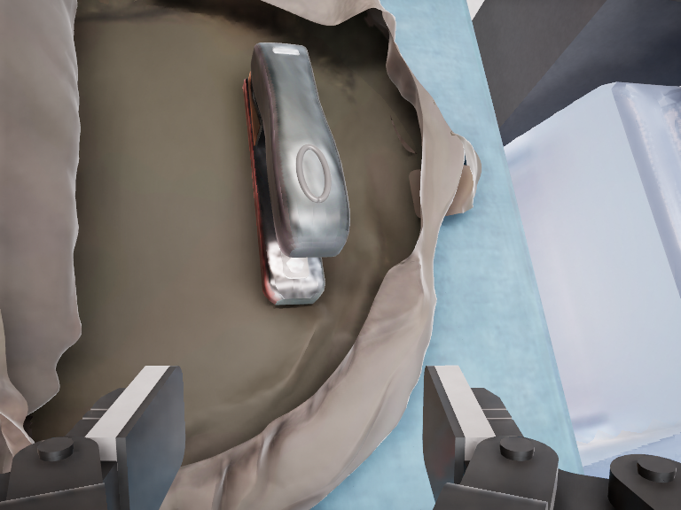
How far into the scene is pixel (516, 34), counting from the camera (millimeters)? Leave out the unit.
639
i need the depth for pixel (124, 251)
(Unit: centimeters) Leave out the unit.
30.8
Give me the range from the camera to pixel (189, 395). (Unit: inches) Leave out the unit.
11.3
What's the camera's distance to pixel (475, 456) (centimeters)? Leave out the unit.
10.1
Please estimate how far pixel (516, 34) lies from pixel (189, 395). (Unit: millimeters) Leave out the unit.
495
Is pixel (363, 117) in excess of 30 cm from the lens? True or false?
true
